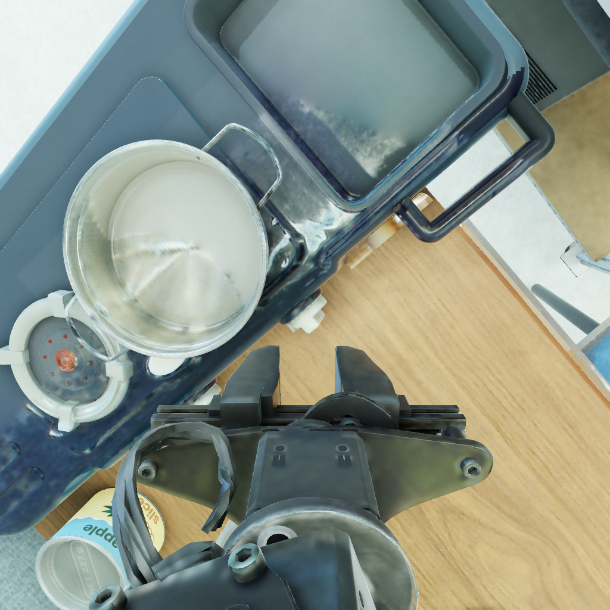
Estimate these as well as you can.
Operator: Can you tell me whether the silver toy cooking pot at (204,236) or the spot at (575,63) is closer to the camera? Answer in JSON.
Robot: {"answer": "silver toy cooking pot at (204,236)"}
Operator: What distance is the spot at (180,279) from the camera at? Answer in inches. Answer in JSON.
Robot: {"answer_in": 9.8}
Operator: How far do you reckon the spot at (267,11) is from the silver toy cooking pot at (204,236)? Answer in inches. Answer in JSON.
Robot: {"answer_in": 5.0}
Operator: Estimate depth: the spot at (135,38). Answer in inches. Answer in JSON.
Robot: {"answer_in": 9.5}
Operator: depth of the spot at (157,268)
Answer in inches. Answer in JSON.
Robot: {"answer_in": 9.9}
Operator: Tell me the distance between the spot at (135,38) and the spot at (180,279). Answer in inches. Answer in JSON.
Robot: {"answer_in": 4.9}
